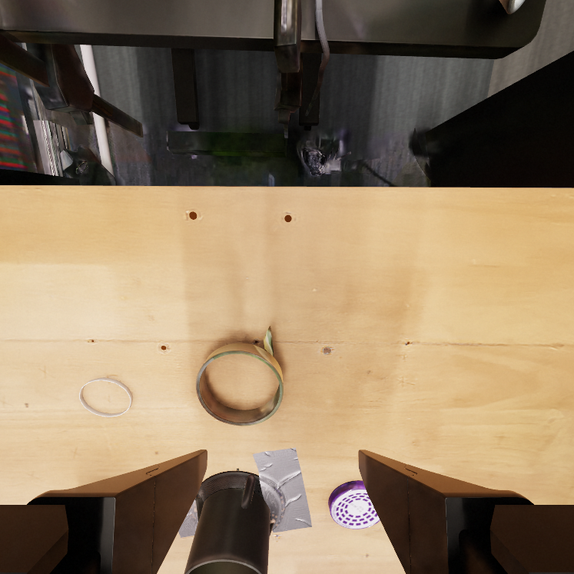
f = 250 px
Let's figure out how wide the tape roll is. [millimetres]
Approximately 83 mm.
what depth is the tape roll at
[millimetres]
Estimated at 229 mm.
